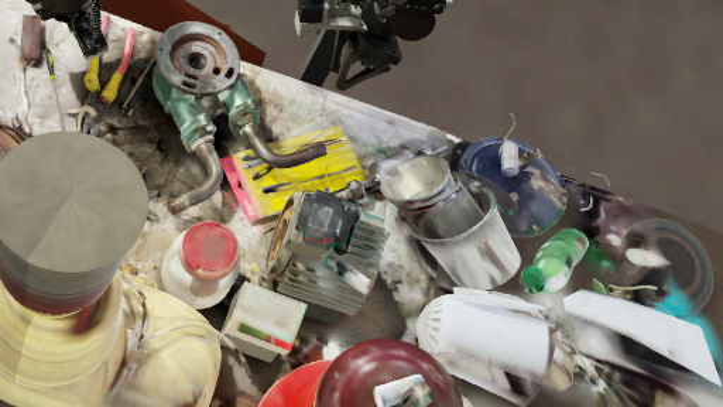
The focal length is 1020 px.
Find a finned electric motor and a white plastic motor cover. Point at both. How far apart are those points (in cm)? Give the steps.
Finned electric motor: pixel (331, 255), depth ≈ 130.7 cm
White plastic motor cover: pixel (517, 339), depth ≈ 137.8 cm
Difference across the image ≈ 27.6 cm
Depth difference = 137.8 − 130.7 = 7.1 cm
Distance = √(difference across the image² + depth difference²) = √(27.6² + 7.1²) = 28.5 cm
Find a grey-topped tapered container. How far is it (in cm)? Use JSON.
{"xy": [60, 248], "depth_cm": 88.9}
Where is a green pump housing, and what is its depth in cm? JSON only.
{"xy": [198, 86], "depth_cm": 141.5}
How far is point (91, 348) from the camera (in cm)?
111.9
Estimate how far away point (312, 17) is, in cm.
132.2
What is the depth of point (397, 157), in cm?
151.9
